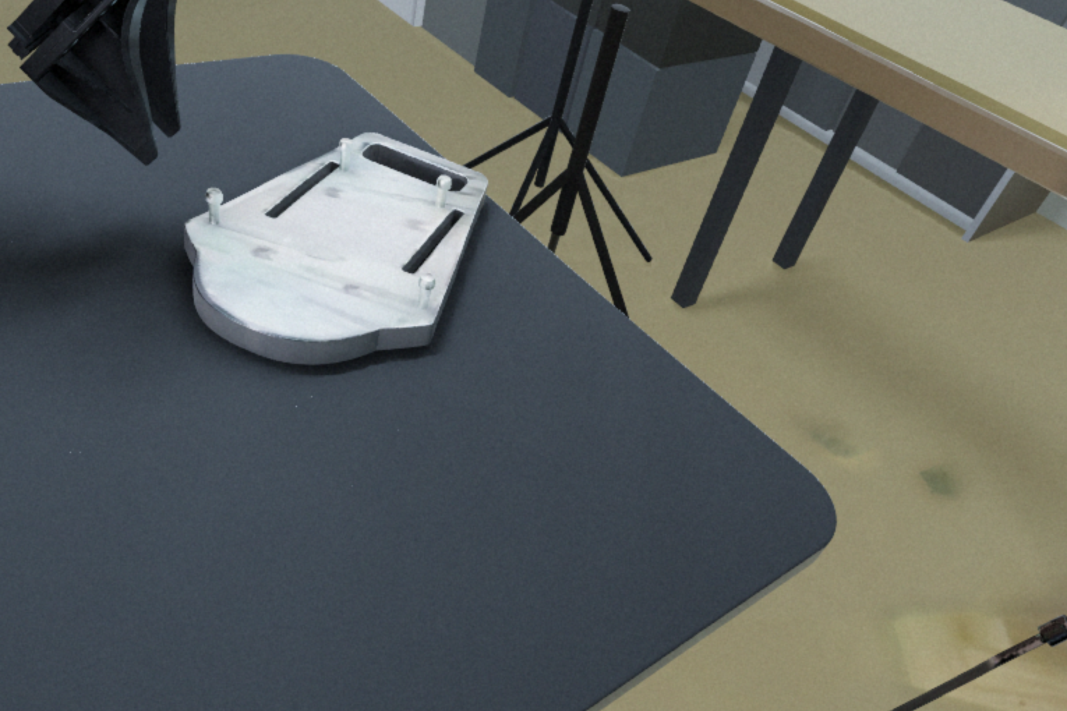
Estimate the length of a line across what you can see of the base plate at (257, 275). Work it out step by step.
Physical size: about 17.6 cm
Edges: (206, 201), (449, 294)
Size in pixels = sqrt((449 - 206)^2 + (294 - 201)^2) = 260 px
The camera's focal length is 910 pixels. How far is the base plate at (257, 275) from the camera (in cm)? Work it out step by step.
Distance from the camera = focal length * physical size / size in pixels = 910 * 17.6 / 260 = 61.6 cm
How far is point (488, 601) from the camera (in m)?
0.482
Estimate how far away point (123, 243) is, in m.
0.633
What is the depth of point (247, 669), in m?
0.429
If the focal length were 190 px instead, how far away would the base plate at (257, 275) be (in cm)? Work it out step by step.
Distance from the camera = focal length * physical size / size in pixels = 190 * 17.6 / 260 = 12.9 cm
